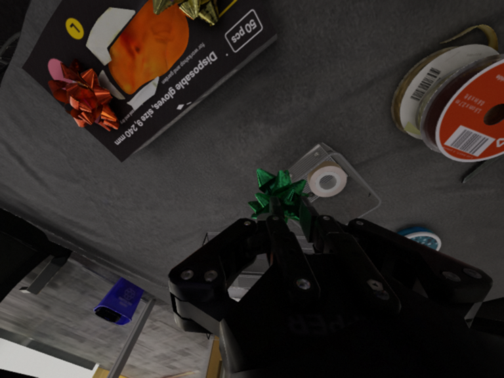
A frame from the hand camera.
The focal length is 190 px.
Say the move that gets the fingers lined up with the spool at [436, 69]. Answer in m. Number only. Count right and up as positive.
Answer: 0.17, 0.12
Say the move that gets the fingers lined up with the red bow at [75, 95]. Answer in m. Number only. Count right and up as positive.
Answer: -0.20, 0.09
Say the move that gets the fingers lined up with point [317, 53]. Answer in m. Number only. Count right and up as positive.
Answer: 0.05, 0.15
Say the move that gets the fingers lined up with point [404, 84]. Answer in m. Number only. Positive means right and up.
Answer: 0.15, 0.11
Looking at the image, does the tape roll at [335, 186] sit to the right of the end effector?
Answer: yes
What is the remaining forward travel for the fingers to reach the tape roll at [335, 186]? Answer in m. Number only.
Answer: 0.12
